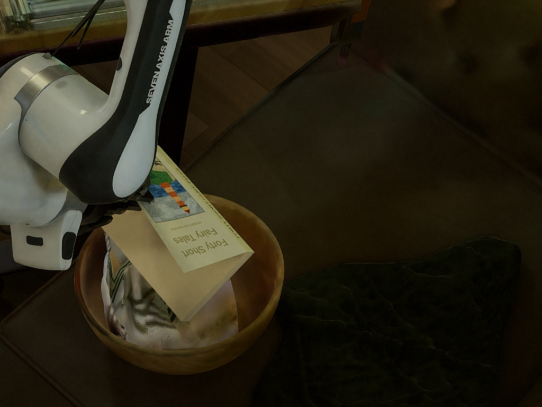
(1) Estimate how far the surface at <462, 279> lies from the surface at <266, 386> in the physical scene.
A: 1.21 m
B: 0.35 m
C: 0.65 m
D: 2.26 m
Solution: B: 0.35 m
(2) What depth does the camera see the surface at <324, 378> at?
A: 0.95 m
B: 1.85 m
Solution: B: 1.85 m
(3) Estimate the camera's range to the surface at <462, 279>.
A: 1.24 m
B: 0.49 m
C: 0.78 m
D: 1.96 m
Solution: D: 1.96 m
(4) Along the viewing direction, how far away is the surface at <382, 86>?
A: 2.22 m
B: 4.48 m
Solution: A: 2.22 m
